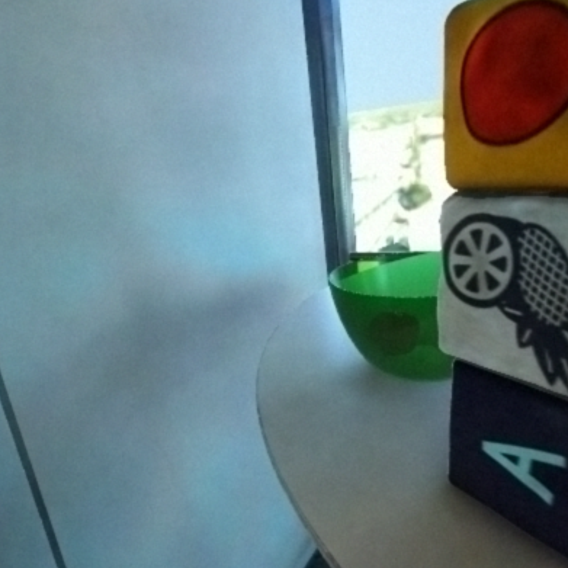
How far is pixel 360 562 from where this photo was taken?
202mm

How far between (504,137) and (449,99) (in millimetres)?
35

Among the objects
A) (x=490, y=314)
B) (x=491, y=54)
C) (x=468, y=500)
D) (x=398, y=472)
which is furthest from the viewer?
(x=398, y=472)

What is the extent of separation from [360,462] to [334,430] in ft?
0.127

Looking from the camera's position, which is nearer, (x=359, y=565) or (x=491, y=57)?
(x=491, y=57)

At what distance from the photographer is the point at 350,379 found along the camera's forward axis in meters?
0.376

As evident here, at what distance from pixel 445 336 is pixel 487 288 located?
0.036 metres

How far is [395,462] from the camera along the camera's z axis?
267 mm

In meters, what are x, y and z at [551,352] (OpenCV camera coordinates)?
(0.107, 0.028, 0.175)

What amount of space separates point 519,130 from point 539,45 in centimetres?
2.8

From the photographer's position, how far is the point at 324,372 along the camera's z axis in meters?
0.394

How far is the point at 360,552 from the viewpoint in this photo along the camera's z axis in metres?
0.208

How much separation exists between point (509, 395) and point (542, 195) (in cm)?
9.2

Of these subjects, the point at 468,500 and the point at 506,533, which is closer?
the point at 506,533

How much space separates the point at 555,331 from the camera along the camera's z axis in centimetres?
17.1

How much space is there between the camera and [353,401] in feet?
1.119

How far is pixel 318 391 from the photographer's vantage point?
36.3cm

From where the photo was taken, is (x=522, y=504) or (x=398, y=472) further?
(x=398, y=472)

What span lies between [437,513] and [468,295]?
0.384ft

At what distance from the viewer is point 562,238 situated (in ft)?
0.537

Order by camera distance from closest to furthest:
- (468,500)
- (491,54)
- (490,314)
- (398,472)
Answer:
1. (491,54)
2. (490,314)
3. (468,500)
4. (398,472)

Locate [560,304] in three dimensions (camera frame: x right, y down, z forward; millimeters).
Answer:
(107, 8, 169)

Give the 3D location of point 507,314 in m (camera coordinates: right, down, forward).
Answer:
(0.096, 0.013, 0.187)
